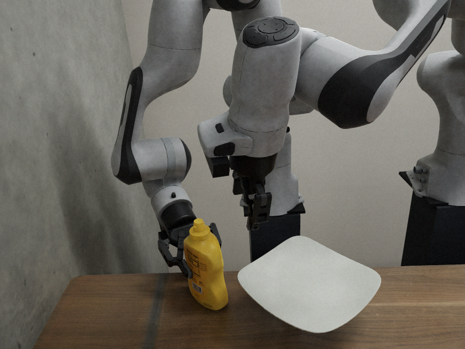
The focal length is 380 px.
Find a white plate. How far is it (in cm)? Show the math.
Position in the image: (291, 277)
Edge pixels: (255, 259), (360, 311)
Span in the image = √((360 − 255)² + (311 − 259)²) = 117 px
Real span ≈ 21.2 cm
Depth = focal length × real span ÷ span in the image = 380 × 21.2 ÷ 117 = 68.9 cm
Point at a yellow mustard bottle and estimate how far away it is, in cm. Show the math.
Position in the image: (207, 292)
Edge pixels: (192, 273), (223, 269)
Span in the image = √((223 − 192)² + (273 − 269)²) = 31 px
Real span ≈ 6.2 cm
Depth = focal length × real span ÷ span in the image = 380 × 6.2 ÷ 31 = 76.0 cm
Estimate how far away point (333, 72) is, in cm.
48.1
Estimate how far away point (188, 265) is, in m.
0.765
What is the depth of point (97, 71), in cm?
116.0
